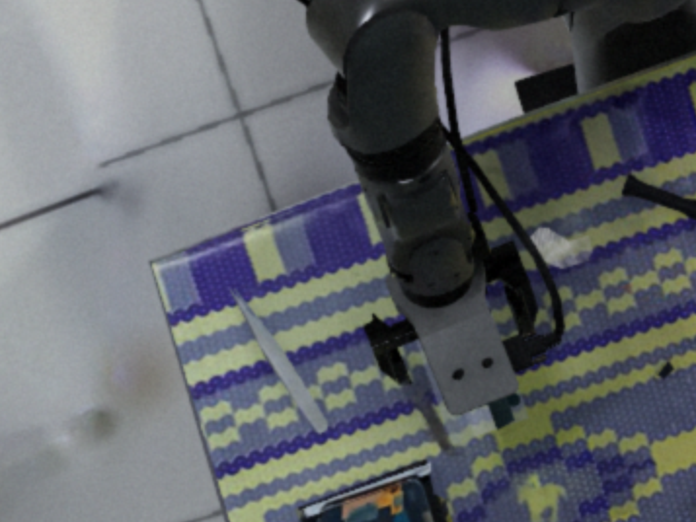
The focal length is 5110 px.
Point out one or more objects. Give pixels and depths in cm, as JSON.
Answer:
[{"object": "black screwdriver", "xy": [675, 201], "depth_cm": 346.8}]

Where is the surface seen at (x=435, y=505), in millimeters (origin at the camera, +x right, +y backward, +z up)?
(59, -3454, -165)

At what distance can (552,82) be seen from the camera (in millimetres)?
4254

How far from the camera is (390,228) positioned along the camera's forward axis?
3.251 metres

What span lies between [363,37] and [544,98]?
1.156 m

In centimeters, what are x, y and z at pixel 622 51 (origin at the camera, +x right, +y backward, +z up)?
(19.2, -357.9, 14.6)

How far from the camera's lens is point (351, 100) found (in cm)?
313.3

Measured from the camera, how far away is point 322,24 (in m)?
3.130

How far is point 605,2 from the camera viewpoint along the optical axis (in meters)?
3.181

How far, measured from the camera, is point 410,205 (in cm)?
321.3

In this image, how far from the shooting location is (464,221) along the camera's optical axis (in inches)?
128.24

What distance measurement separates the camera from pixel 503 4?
313.9 centimetres
